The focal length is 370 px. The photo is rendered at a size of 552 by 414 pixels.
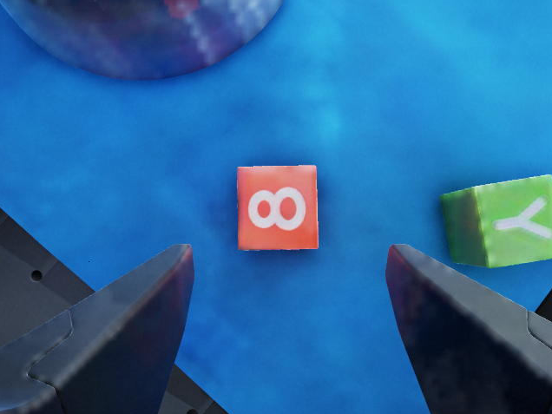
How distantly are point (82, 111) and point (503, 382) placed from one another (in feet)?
0.583

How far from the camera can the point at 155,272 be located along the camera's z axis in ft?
0.246

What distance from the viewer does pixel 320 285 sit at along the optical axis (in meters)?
0.161

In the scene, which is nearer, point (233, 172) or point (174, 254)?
point (174, 254)

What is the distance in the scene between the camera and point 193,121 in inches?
6.54

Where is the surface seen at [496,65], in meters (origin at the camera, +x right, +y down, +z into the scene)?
(0.100, -0.064, 0.169)

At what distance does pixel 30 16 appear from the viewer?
141 mm

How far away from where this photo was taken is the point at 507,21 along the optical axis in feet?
0.559

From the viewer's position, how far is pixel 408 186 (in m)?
0.164

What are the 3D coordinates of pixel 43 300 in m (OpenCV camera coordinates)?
(-0.100, 0.040, 0.160)

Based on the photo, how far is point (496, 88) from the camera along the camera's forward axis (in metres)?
0.168

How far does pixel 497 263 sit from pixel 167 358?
4.56 inches

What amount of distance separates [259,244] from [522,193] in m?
0.096

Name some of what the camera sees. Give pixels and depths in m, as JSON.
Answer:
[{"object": "green cube", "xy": [510, 236], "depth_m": 0.133}, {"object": "red cube", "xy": [287, 210], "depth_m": 0.133}]

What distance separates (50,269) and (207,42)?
118mm

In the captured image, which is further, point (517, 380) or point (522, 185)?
point (522, 185)

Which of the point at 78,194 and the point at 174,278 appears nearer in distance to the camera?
the point at 174,278

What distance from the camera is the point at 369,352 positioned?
6.23 inches
